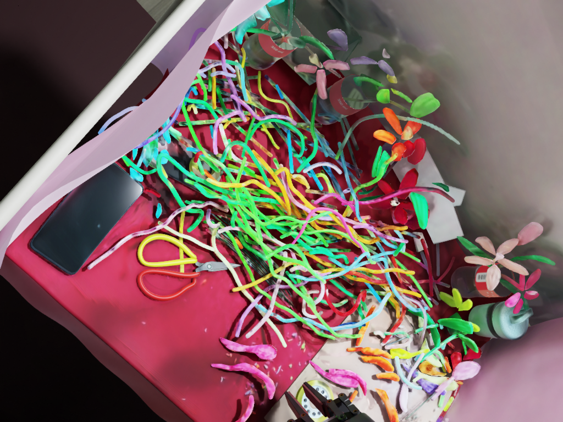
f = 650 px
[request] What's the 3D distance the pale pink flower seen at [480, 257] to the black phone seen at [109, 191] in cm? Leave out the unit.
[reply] 59.6
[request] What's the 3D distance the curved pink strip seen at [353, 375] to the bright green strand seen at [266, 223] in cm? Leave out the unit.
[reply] 29.4
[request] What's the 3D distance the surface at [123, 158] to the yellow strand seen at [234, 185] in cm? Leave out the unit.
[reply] 16.3
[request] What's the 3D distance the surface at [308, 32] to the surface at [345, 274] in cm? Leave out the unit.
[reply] 38.1
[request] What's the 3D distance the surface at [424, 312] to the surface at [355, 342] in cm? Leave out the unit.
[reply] 13.7
